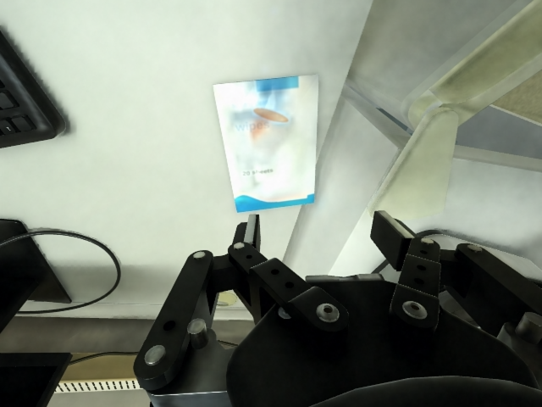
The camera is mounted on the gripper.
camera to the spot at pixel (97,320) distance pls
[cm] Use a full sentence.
From the viewpoint of this photo, the spot at pixel (97,320) is 60.4 centimeters away.
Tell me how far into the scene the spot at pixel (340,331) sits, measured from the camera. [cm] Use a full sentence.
The distance from the camera to the spot at pixel (340,331) is 6.3 centimeters.
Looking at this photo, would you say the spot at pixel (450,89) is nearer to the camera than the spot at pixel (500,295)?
no
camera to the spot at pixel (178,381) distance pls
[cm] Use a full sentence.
The z-distance from the camera to the spot at pixel (178,381) is 6.8 centimeters.
